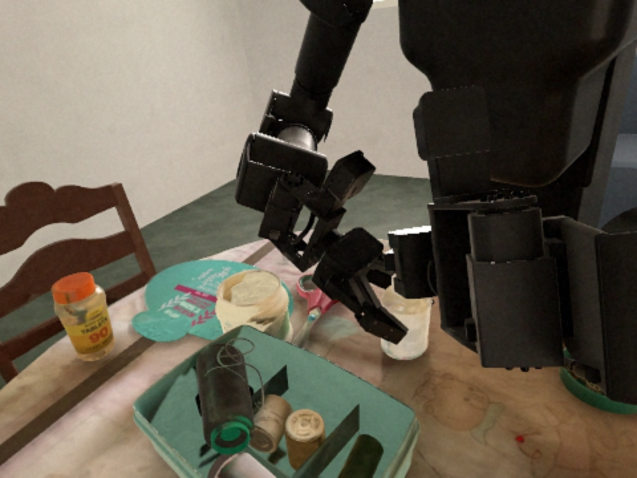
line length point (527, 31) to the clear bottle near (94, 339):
614 mm
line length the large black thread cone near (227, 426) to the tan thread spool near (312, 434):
74 mm
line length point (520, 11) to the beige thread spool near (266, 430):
490 mm
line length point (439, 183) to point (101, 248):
881 mm
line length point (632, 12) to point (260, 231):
458 mm
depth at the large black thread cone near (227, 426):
355 mm
